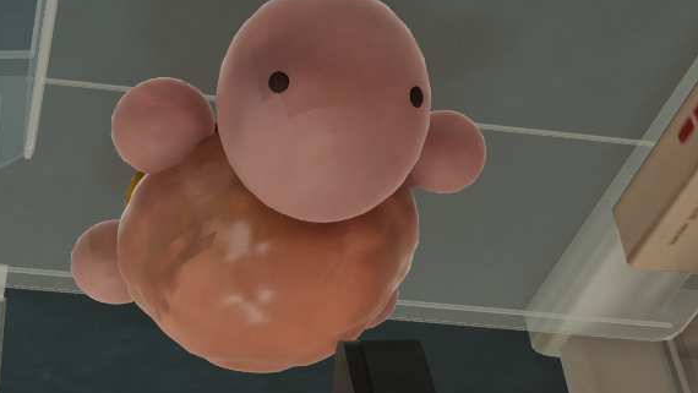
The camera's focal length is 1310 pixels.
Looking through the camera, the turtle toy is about 7.6 in away.
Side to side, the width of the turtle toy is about 2.1 in.
